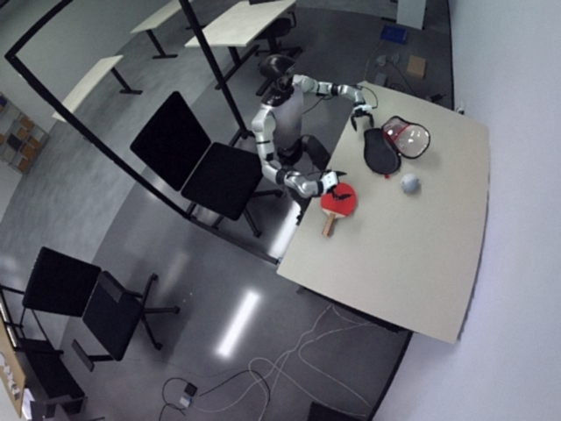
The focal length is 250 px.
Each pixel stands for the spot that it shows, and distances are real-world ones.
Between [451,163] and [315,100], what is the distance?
1.675 m

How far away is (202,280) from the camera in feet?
6.087

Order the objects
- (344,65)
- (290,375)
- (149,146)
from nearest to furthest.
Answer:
(149,146), (290,375), (344,65)

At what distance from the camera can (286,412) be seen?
1354mm

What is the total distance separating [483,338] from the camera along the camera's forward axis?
0.610m

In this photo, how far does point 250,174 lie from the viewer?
1.579 m

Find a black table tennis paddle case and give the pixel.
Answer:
(395, 143)

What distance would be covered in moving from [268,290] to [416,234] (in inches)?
44.30

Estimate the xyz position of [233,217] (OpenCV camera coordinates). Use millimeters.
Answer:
(-281, 45, 1496)

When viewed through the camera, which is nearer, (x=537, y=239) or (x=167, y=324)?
(x=537, y=239)

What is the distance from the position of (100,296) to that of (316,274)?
151.9cm

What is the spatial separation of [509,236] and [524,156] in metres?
0.332

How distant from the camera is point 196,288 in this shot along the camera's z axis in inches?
72.33

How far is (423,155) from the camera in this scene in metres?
1.081

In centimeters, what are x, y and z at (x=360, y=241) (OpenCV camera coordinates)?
(32.6, 12.7, 98.8)

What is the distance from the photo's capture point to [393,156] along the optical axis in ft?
3.636

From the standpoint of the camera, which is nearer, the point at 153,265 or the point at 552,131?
the point at 552,131

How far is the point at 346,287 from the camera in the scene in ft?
3.047
